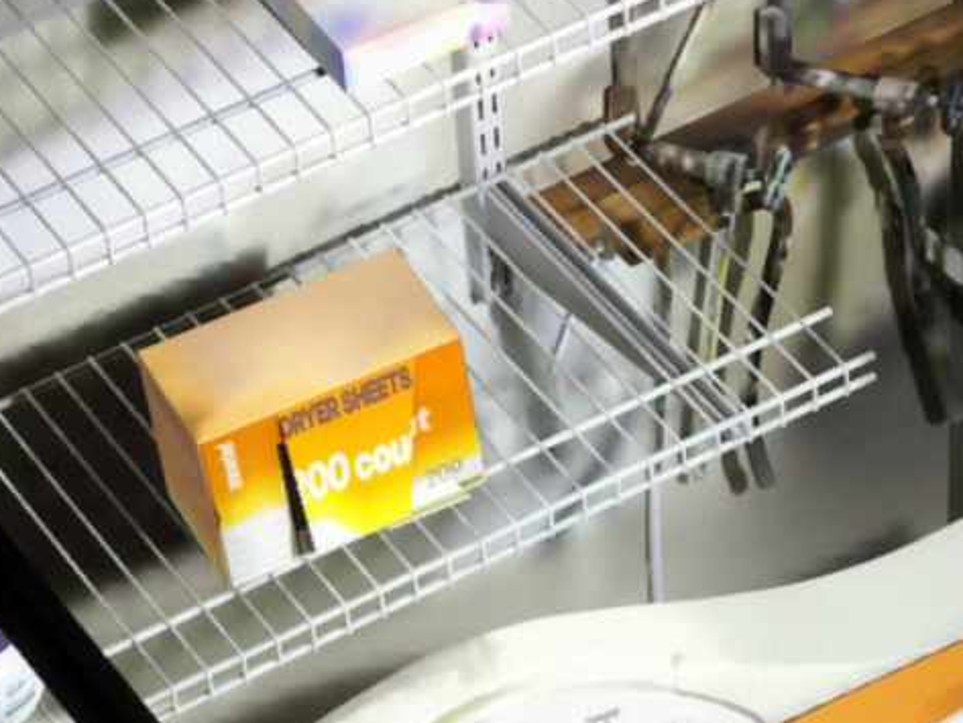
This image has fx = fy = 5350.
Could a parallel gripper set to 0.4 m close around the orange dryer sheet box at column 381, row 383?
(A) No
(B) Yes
B
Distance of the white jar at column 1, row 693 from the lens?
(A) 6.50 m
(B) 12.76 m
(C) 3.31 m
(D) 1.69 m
C
